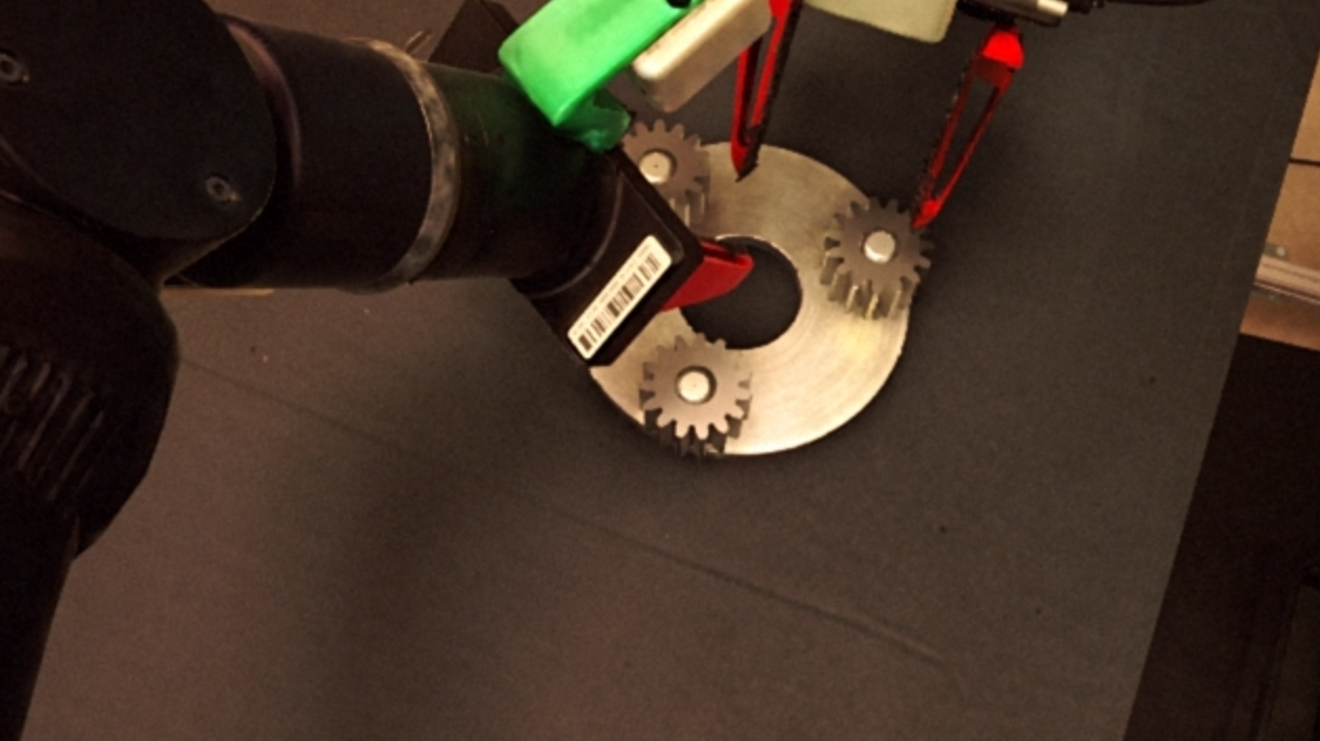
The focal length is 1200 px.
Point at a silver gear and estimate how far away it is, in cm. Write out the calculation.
Pixel: (656, 402)
Endpoints: (695, 339), (695, 452)
Apparent size = 452 - 339 = 113 px
Physical size ≈ 4.4 cm
Distance from the camera = focal length · physical size / apparent size = 1200 · 4.4 / 113 = 46.7 cm
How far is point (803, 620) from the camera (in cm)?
45.1
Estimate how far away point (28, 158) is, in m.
0.194
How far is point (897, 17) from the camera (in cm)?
33.3
